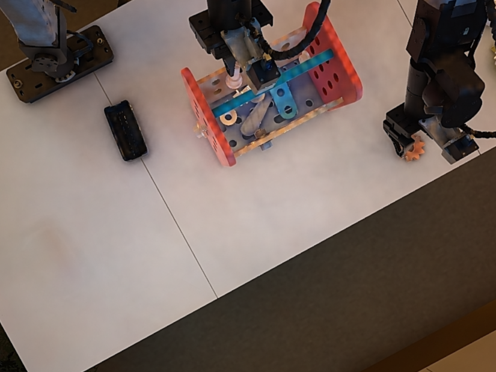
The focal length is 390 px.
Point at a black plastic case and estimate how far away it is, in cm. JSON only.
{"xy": [130, 134], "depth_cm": 76.8}
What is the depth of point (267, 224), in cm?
77.5
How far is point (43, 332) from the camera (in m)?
0.77
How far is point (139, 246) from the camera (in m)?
0.77
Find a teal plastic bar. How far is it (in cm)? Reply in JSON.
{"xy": [287, 94], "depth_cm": 74.5}
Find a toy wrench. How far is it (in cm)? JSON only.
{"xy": [257, 115], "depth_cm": 75.1}
